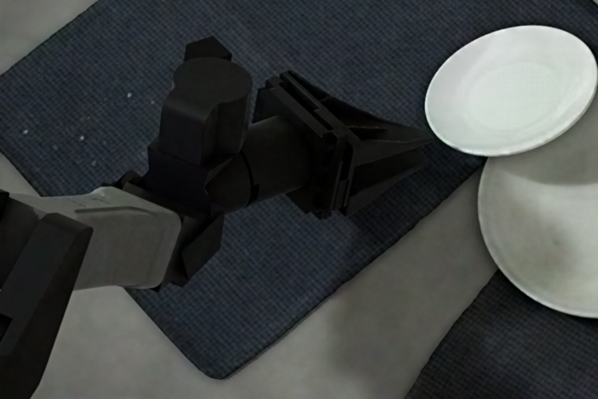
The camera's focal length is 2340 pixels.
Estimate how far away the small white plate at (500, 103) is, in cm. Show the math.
Actual size ≈ 13.9 cm
Edges: (427, 119), (596, 62)
Size in pixels = √((596 − 427)² + (119 − 62)²) = 178 px
Depth = focal length × actual size / size in pixels = 2340 × 13.9 / 178 = 182.7 cm
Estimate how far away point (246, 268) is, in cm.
181.6
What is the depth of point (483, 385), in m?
1.755
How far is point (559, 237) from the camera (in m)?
1.799
